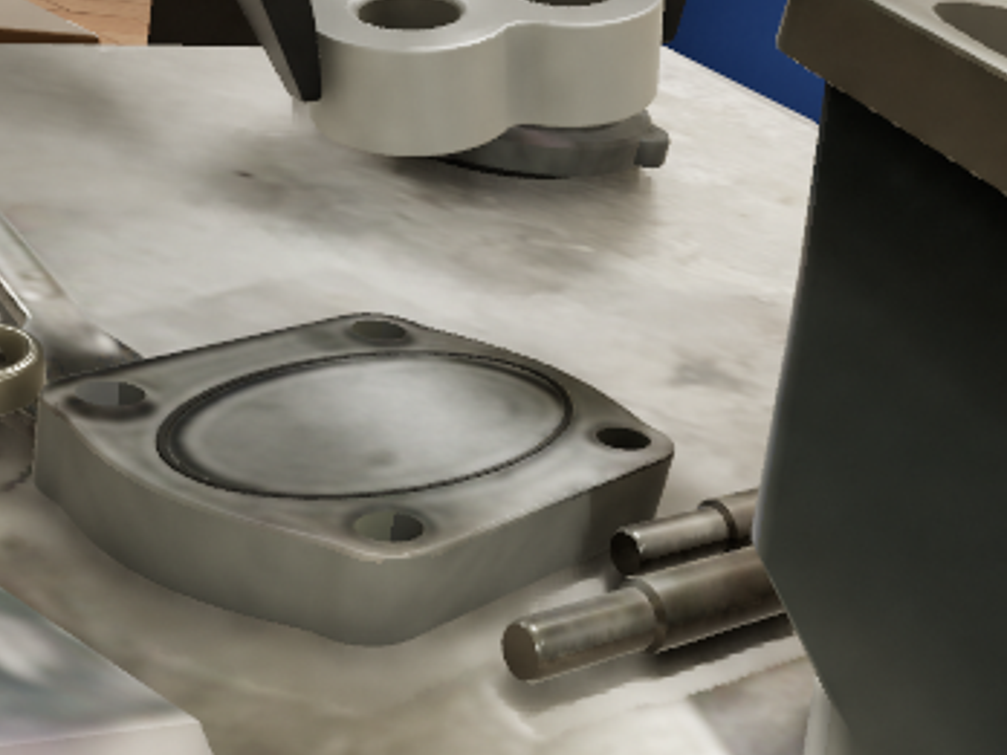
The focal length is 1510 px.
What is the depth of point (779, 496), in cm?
21.2
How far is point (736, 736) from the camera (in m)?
0.246
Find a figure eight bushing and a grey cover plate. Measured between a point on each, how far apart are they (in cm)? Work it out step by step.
Figure eight bushing: at (392, 33), depth ≈ 28.2 cm
Grey cover plate: at (186, 481), depth ≈ 23.5 cm
Gap across the image ≈ 8.6 cm
Depth gap = 28.2 − 23.5 = 4.7 cm
Distance = √(gap across the image² + depth gap²) = √(8.6² + 4.7²) = 9.8 cm
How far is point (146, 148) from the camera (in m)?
0.394
